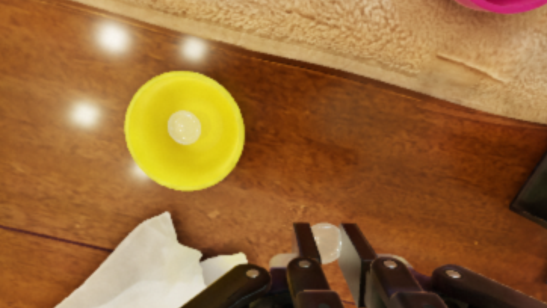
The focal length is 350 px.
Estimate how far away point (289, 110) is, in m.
0.202
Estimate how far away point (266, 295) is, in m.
0.114
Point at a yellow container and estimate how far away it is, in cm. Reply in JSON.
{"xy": [163, 157], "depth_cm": 19.9}
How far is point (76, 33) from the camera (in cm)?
19.5
